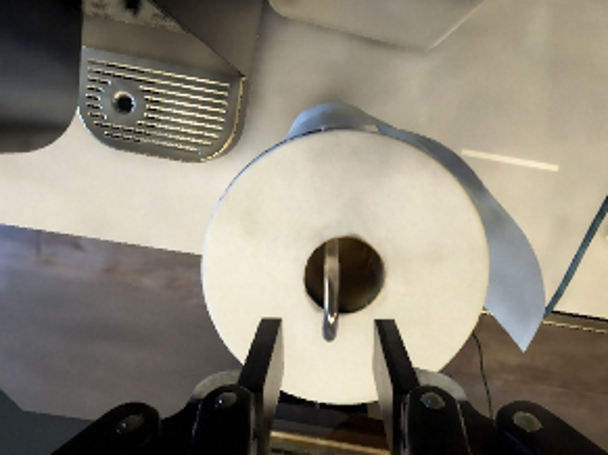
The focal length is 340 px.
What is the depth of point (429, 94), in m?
0.468
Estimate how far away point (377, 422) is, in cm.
74.1
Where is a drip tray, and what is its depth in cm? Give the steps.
Pixel: (141, 122)
Edges: (150, 156), (167, 62)
Apparent size = sqrt((167 - 150)**2 + (156 - 62)**2) = 96 px
True size ~ 11.7 cm
Distance = focal length * true size / apparent size = 340 * 11.7 / 96 = 41.4 cm
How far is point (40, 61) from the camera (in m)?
0.231
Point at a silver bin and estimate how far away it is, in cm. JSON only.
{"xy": [362, 11], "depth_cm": 37.2}
